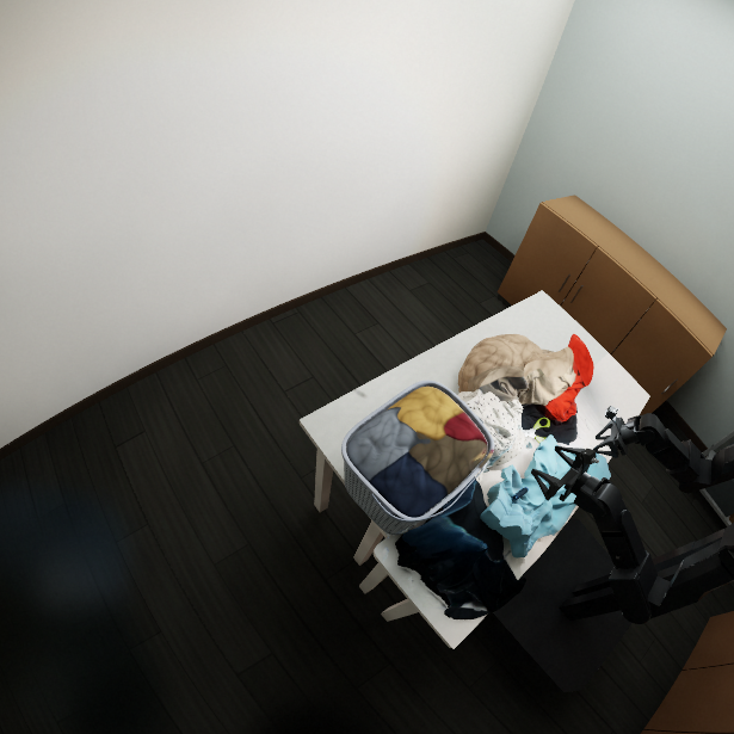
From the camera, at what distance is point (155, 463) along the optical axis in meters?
1.780

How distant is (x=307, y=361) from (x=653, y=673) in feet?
8.284

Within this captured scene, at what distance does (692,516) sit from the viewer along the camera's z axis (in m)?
1.941

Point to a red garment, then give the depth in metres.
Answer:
(566, 403), 1.257 metres

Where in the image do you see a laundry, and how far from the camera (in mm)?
[388, 451], 899 mm

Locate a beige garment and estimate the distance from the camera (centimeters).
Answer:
(519, 375), 121.1 centimeters

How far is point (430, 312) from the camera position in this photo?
2617mm

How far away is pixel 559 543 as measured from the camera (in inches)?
60.60

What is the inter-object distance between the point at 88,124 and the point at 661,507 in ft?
10.749

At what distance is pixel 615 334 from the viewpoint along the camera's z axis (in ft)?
6.976

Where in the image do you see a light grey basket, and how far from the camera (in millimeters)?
(352, 479), 955 millimeters

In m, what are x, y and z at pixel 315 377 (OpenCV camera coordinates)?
(-0.269, 0.055, 2.196)

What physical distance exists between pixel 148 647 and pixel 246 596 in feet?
1.631

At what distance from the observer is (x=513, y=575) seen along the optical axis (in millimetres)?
982

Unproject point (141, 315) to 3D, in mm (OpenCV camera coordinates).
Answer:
(-1063, -255, 1782)

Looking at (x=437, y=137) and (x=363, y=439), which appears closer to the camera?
(x=363, y=439)

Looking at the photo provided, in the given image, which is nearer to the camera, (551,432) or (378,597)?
(551,432)

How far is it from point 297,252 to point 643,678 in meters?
2.884

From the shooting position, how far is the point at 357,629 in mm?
1468

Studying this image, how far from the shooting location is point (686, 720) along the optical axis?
3.173 feet

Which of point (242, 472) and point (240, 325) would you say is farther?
point (240, 325)
